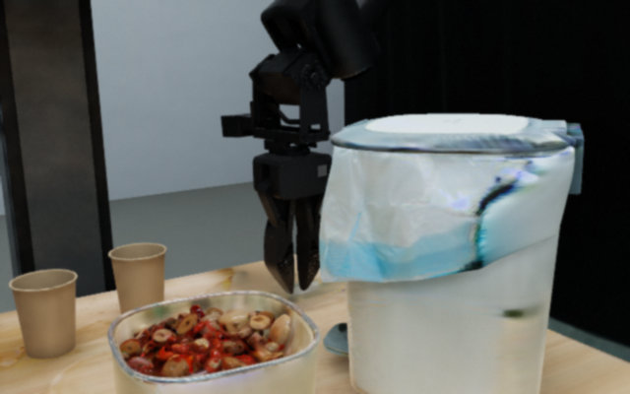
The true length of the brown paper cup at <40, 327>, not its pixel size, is 10.2 cm.
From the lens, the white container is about 54.7 cm away.
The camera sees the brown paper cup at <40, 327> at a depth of 74.8 cm.
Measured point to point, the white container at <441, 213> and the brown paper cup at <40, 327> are 46.4 cm apart.
